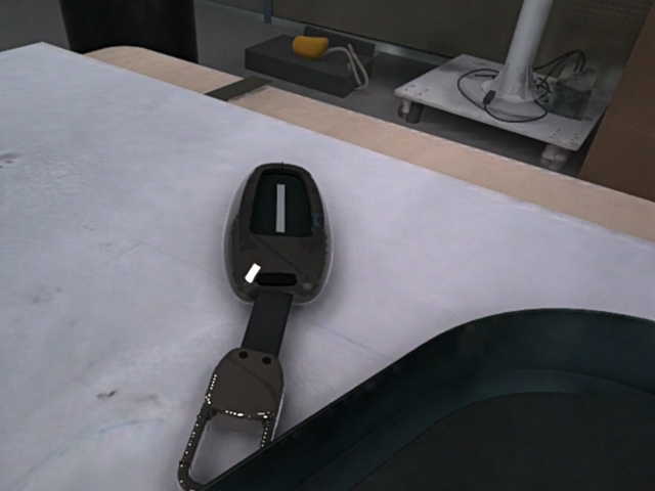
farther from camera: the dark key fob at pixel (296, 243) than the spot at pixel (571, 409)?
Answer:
Yes.
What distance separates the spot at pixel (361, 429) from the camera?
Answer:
Along the camera's viewing axis, the spot at pixel (361, 429) is 13.8 centimetres out.
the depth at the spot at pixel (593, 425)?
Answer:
The depth of the spot at pixel (593, 425) is 15.2 centimetres.
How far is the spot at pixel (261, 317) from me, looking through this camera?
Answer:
In this image, the depth of the spot at pixel (261, 317) is roughly 16.4 centimetres.
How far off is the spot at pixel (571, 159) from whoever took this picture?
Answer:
The camera's distance to the spot at pixel (571, 159) comes out to 174.2 centimetres.
